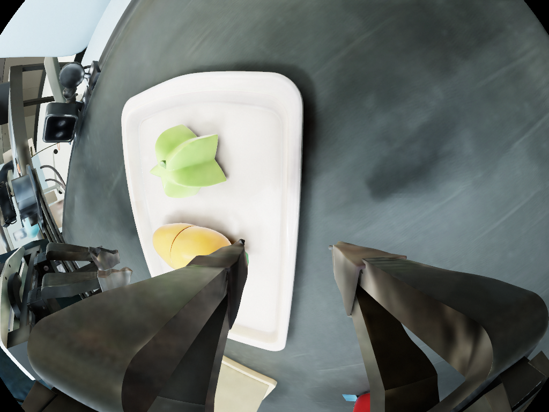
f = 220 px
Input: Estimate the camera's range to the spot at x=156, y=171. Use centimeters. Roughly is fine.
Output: 12 cm
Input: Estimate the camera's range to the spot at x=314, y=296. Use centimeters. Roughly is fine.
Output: 15 cm
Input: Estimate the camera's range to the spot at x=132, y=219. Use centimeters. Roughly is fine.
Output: 20 cm
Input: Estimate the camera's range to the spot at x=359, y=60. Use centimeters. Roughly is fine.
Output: 9 cm
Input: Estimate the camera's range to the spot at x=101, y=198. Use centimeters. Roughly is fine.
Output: 22 cm
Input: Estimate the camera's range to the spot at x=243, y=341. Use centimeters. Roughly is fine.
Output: 19 cm
